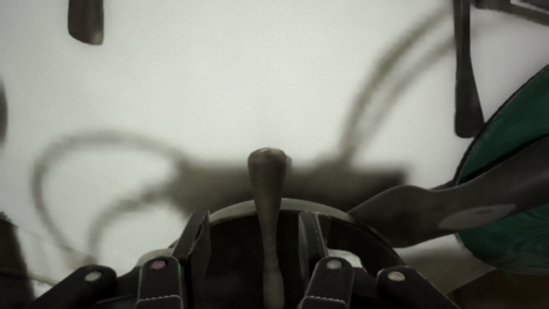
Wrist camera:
In three-dimensional space, how far apart are pixel (23,264) and the utensil at (261,178)?
Close to 0.212 meters.
Which one is less deep in the scene, pixel (186,187) or pixel (506,95)?
Pixel (506,95), I think.
Quick one: depth of the utensil at (261,178)?
0.214 meters, roughly.
Which is at a greater distance from the camera, pixel (306,97) or pixel (69,205)?
Pixel (69,205).
What's the distance from my viewpoint to pixel (23,264)?
Looks like 0.297 meters.
Estimate how far from the lens pixel (376,212) is.
I'd estimate 0.259 meters.
Range to pixel (31,146)?
Approximately 0.255 meters.
